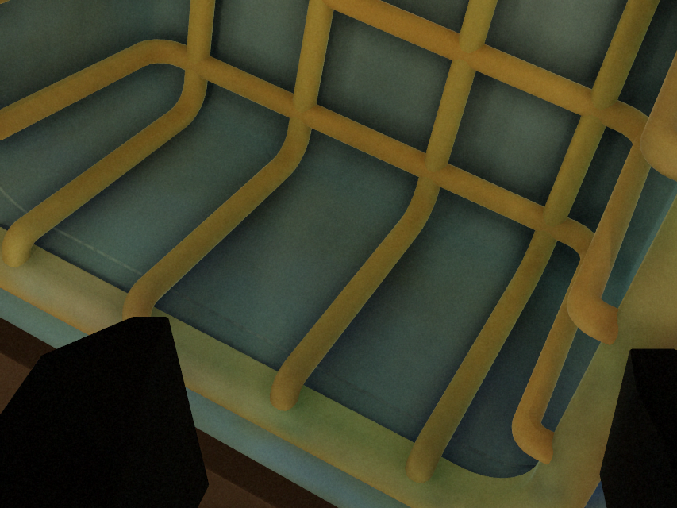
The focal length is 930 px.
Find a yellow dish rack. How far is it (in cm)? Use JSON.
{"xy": [61, 289], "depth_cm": 15.8}
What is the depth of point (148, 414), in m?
0.089
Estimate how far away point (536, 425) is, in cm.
13.2
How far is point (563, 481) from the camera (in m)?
0.131
